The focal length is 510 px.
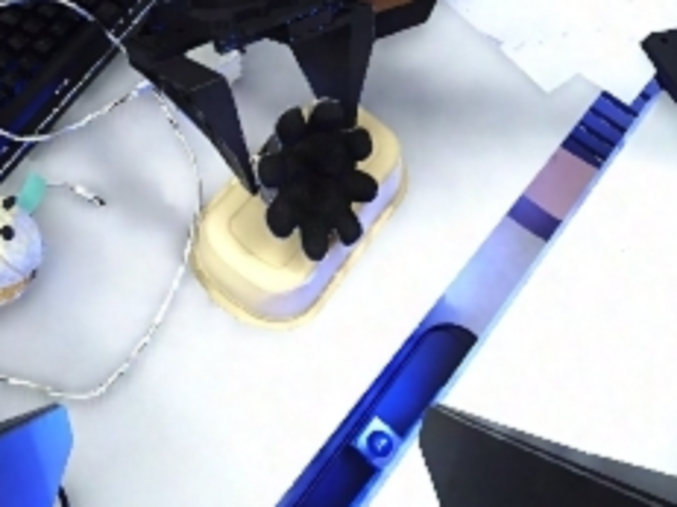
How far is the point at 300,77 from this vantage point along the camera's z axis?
0.430 meters

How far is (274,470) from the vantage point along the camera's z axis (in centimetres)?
34.3

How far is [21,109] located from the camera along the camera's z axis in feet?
1.105

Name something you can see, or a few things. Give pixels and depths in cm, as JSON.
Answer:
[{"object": "plush toy", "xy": [1, 238], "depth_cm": 28.8}, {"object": "white paper sheet", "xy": [531, 13], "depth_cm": 49.2}]

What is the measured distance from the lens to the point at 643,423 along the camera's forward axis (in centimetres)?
39.8

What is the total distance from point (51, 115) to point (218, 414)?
0.849 feet

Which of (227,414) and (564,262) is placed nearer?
(227,414)

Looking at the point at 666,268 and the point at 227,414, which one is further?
the point at 666,268

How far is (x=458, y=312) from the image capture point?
46.95 inches

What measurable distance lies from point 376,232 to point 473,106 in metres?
0.147

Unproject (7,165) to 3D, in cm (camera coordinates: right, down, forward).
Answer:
(-25.5, -6.8, 34.2)

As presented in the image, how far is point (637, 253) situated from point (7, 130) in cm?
48.2

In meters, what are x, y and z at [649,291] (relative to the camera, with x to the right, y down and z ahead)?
(0.212, 0.021, 0.429)

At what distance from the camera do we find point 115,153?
379mm

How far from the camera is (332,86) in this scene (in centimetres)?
31.6

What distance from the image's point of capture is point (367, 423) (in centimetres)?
93.8

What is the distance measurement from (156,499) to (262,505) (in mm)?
66
